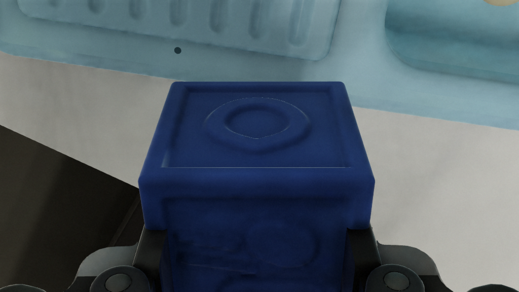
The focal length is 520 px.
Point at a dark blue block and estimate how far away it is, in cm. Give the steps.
Pixel: (261, 169)
Edge pixels: (138, 186), (374, 186)
Apparent size = 374 − 138 = 236 px
Physical size ≈ 5.3 cm
Depth = focal length × physical size / apparent size = 520 × 5.3 / 236 = 11.7 cm
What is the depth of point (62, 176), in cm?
115.9
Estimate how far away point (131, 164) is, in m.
0.362
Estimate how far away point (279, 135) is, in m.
0.133
